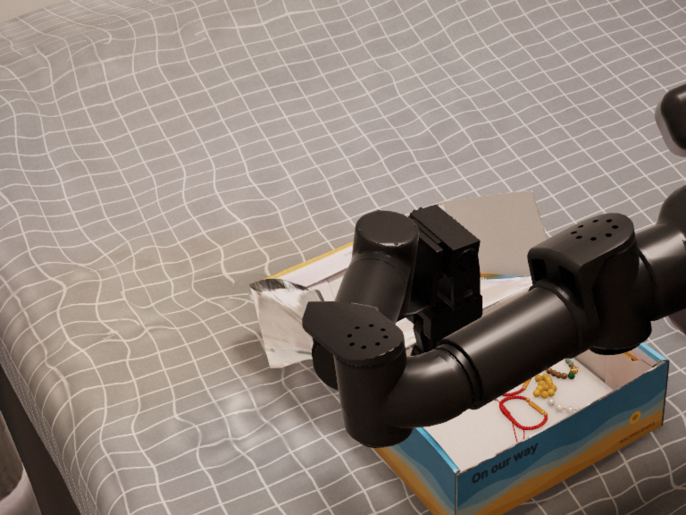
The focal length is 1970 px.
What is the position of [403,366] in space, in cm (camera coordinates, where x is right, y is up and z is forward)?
(6.3, -11.4, 207.1)

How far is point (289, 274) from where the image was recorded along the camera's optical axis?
291.7 cm

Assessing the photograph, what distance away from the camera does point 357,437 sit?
6.912 ft

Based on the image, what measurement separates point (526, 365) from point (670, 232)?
244 mm

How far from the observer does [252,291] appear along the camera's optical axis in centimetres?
288.6

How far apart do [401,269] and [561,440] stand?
0.490 m

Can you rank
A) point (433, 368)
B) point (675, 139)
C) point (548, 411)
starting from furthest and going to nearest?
1. point (548, 411)
2. point (675, 139)
3. point (433, 368)

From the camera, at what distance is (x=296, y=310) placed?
9.174 ft

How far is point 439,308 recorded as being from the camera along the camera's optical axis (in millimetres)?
2400

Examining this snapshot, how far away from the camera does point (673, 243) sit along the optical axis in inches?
86.65

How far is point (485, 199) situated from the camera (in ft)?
9.662

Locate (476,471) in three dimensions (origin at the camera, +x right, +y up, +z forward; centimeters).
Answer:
(17.4, -27.9, 256.4)

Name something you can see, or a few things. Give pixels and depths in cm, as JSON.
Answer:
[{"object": "yellow bead bracelet", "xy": [546, 385], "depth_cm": 281.3}, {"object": "red cord bracelet", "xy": [540, 409], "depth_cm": 278.2}]

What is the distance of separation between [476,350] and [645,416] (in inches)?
27.75

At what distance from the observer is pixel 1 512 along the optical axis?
2.808 meters

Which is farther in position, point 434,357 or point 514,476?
point 514,476

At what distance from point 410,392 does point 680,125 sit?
0.457 metres

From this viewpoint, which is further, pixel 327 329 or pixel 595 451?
pixel 595 451
